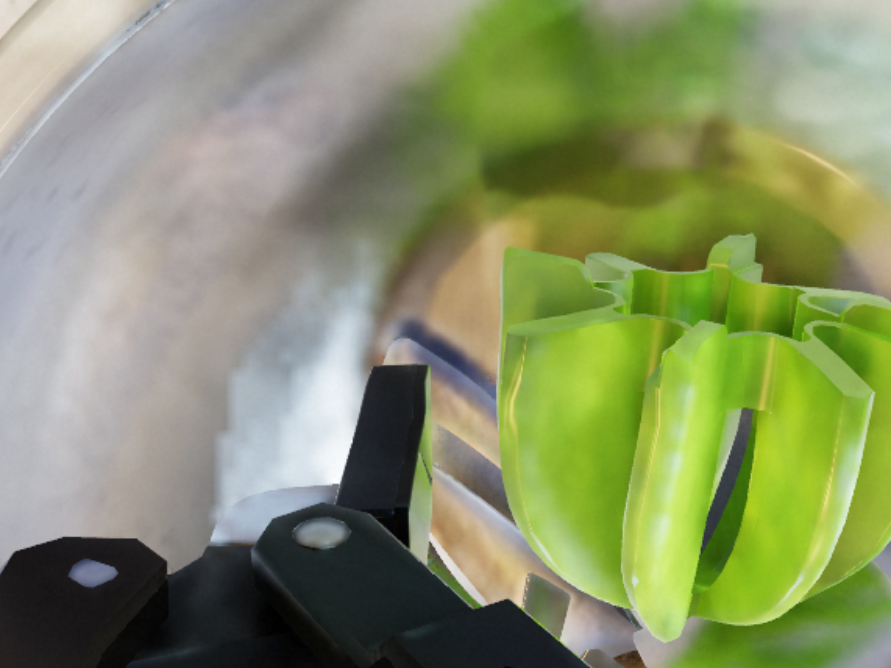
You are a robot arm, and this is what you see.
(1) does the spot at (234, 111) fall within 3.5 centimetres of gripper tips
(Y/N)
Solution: N
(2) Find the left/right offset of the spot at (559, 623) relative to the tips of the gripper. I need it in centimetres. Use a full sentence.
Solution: The left-right offset of the spot at (559, 623) with respect to the end effector is 1.7 centimetres left.
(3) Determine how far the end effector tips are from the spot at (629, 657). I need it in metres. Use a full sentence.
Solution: The Euclidean distance from the gripper fingertips to the spot at (629, 657) is 0.075 metres.
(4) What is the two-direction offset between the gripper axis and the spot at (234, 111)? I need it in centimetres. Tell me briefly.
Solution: Move 6.0 centimetres left and 3.8 centimetres up.
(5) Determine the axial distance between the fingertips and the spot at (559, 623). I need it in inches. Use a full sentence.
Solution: The forward distance from the fingertips along the approach axis to the spot at (559, 623) is 1.1 inches.
